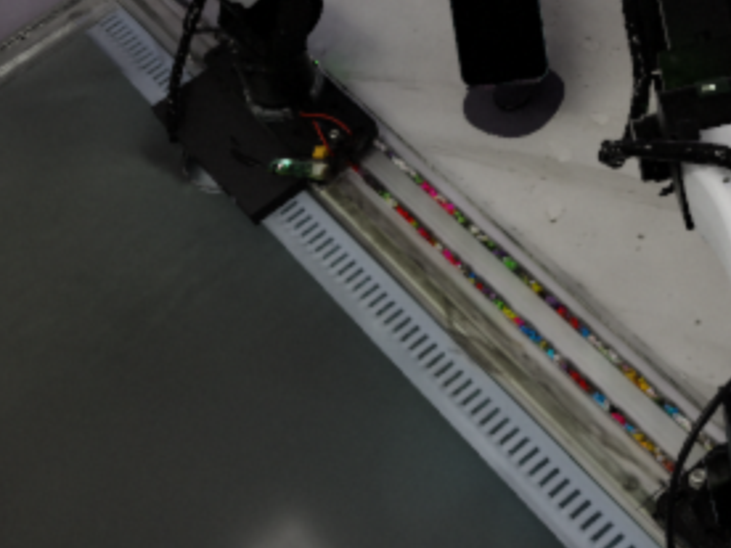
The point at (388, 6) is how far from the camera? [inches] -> 50.0 inches
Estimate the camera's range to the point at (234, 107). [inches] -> 48.5 inches
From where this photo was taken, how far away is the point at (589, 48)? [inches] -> 46.2 inches
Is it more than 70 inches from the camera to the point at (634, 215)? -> No
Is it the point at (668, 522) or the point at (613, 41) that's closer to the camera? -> The point at (668, 522)
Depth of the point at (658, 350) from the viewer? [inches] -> 39.0 inches
